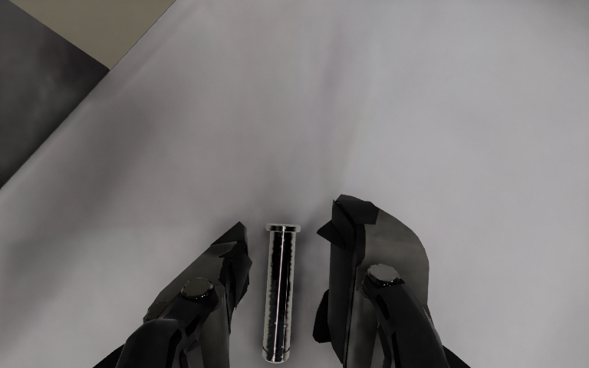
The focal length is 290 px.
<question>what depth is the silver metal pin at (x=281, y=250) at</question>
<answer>12.7 centimetres</answer>
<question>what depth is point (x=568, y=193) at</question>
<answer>15.5 centimetres</answer>
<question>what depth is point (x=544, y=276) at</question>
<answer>14.8 centimetres</answer>
